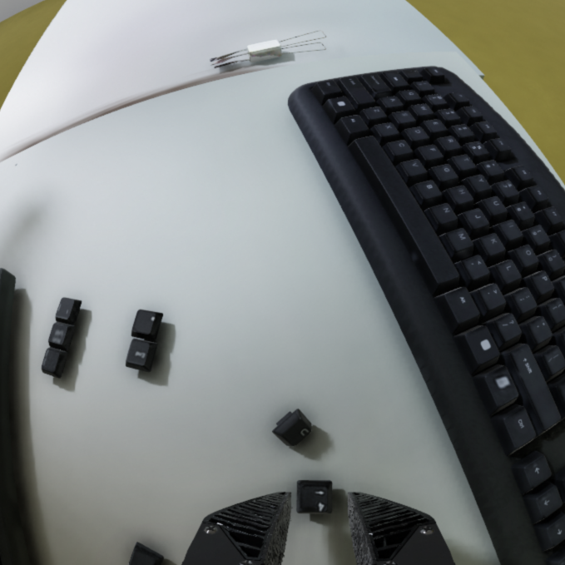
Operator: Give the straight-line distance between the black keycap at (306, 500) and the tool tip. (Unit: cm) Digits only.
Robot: 1.0
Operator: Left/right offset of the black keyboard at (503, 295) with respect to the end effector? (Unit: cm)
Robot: right 10.5
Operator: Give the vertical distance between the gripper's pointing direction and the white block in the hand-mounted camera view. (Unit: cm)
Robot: up 37.5
